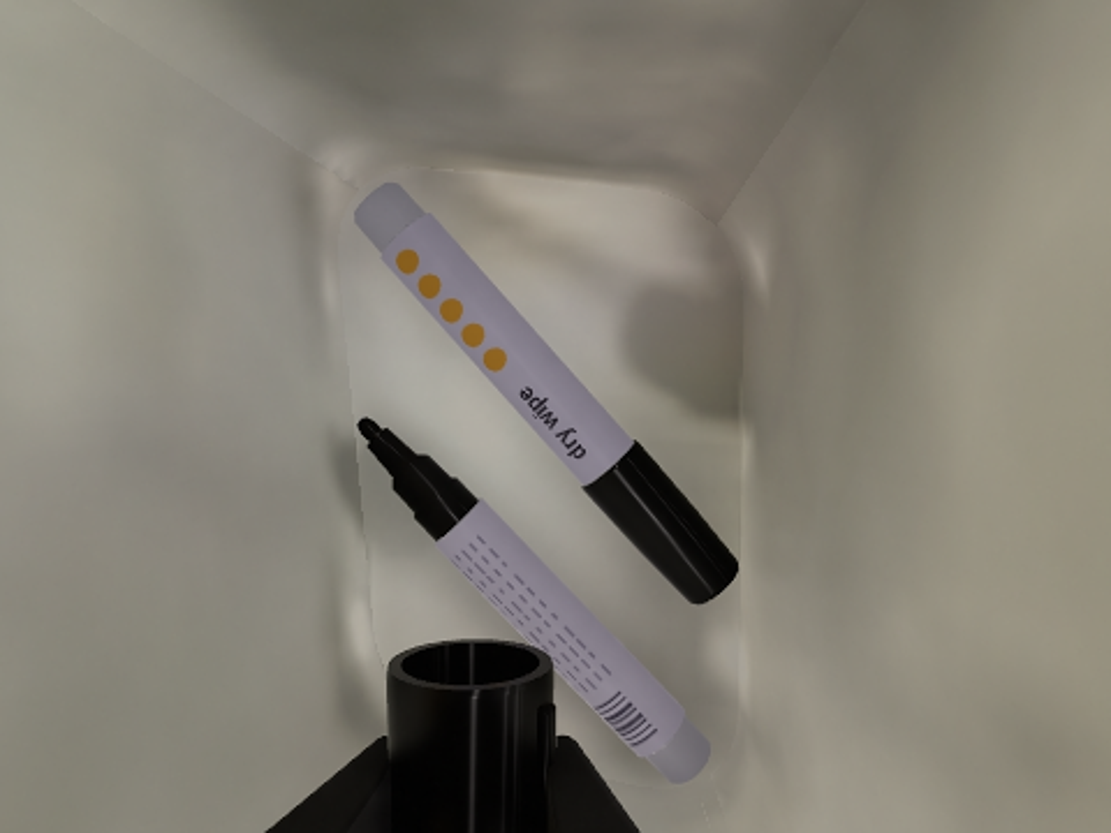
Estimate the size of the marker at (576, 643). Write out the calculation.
Actual span ≈ 12.2 cm
Edges: (359, 419), (700, 772)
Span in the image = √((700 - 359)² + (772 - 419)²) = 491 px
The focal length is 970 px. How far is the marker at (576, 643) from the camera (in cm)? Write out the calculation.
Distance = focal length · actual span / span in the image = 970 · 12.2 / 491 = 24.1 cm
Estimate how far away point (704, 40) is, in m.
0.163
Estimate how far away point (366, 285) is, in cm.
24.7
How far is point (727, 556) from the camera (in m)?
0.238
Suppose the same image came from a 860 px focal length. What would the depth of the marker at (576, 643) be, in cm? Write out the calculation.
Distance = focal length · actual span / span in the image = 860 · 12.2 / 491 = 21.4 cm
